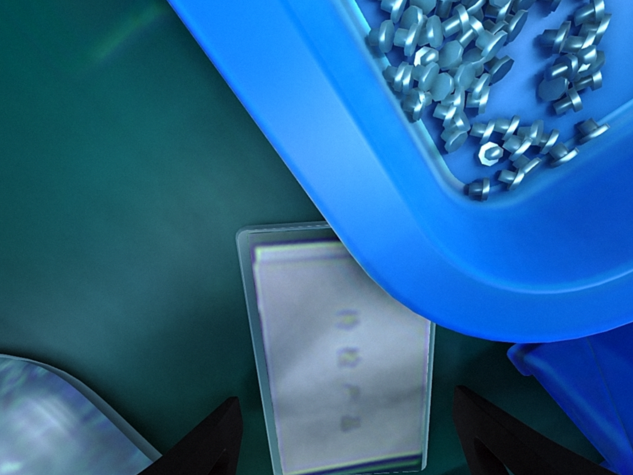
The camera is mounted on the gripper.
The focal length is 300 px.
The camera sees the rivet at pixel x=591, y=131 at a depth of 7.3 cm.
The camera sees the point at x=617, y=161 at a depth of 6.8 cm.
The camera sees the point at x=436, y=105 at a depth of 7.5 cm.
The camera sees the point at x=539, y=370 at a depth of 8.6 cm.
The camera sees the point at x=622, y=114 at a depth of 7.4 cm.
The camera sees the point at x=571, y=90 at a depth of 6.9 cm.
